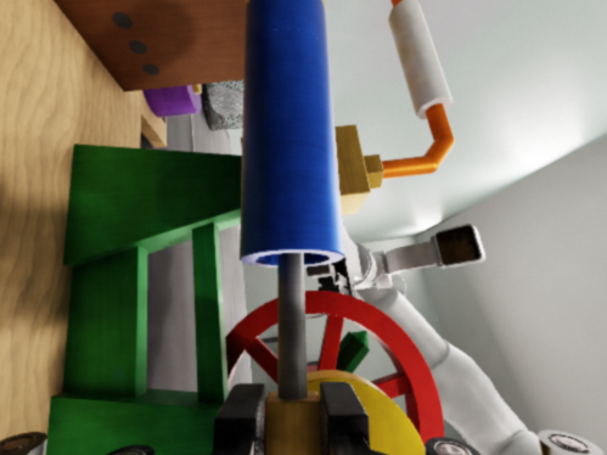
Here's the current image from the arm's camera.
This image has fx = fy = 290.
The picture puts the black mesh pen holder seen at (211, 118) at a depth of 43.2cm.
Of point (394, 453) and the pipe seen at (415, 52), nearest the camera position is point (394, 453).
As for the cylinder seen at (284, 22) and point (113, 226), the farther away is point (113, 226).
